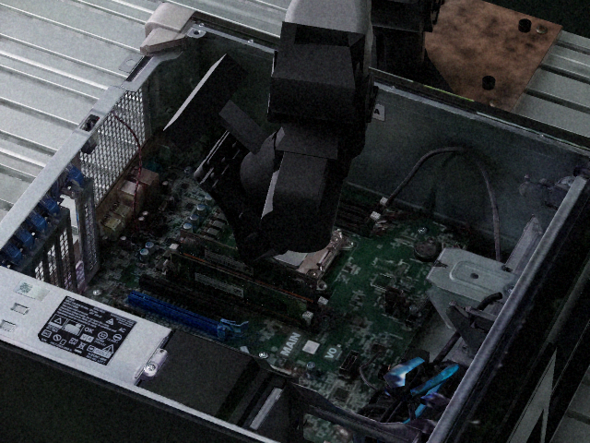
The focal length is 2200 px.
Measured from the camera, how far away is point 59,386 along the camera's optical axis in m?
1.712

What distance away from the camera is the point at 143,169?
6.606 ft

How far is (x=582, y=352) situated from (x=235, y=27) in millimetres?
420

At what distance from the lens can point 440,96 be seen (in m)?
1.902

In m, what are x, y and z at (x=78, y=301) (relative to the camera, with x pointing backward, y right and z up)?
(-1.745, -0.171, -0.063)

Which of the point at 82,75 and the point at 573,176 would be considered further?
the point at 82,75

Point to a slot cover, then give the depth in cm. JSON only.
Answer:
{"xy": [63, 220], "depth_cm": 186.4}

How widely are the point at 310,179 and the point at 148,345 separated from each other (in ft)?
0.591

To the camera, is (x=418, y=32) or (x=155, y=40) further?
(x=418, y=32)

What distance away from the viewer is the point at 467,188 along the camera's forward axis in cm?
196.3

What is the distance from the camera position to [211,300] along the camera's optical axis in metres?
1.928

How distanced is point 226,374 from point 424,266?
33.2 centimetres

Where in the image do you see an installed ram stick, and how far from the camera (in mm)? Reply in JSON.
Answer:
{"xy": [230, 281], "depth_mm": 1924}

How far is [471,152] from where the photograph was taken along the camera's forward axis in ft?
6.301

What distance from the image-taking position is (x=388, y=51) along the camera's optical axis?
2106mm

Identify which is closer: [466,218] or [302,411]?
[302,411]

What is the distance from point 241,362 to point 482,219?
366mm

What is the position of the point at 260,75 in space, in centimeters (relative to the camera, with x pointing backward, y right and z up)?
(-199.1, -3.1, 13.2)

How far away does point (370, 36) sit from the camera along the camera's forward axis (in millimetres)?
1725
